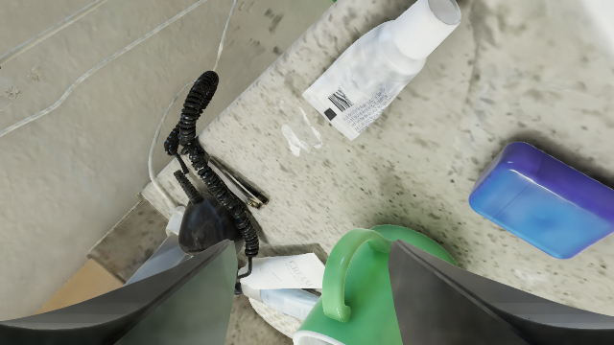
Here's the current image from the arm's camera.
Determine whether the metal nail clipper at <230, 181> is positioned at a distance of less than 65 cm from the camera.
yes

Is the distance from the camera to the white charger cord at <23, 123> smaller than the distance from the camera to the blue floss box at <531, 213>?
no

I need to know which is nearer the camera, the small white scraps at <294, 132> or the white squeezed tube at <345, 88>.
The white squeezed tube is nearer.

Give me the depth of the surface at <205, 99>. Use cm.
I'd say 39.1 cm.

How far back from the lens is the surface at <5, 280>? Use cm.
I'd estimate 43.4 cm.

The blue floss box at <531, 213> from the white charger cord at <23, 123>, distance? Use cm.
They're about 43.0 cm apart.

